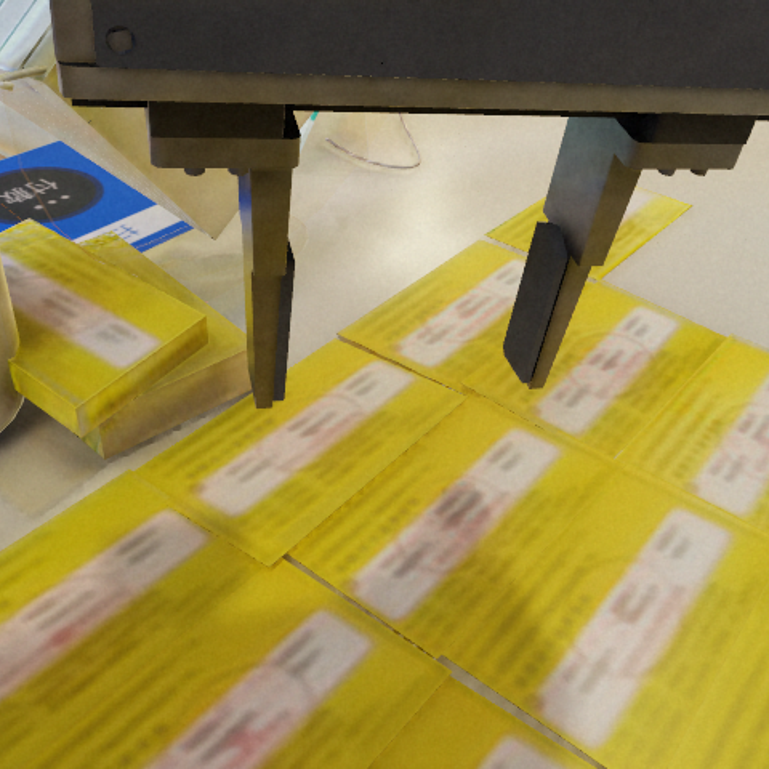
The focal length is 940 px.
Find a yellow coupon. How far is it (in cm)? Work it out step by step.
Location: (649, 654)
Endpoints: (528, 564), (720, 668)
Size in pixels = sqrt((720 - 528)**2 + (668 - 564)**2) = 218 px
True size ~ 5.2 cm
Distance from the camera = focal length * true size / size in pixels = 940 * 5.2 / 218 = 22.4 cm
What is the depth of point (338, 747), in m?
0.198
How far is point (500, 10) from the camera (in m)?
0.161
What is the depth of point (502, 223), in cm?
39.8
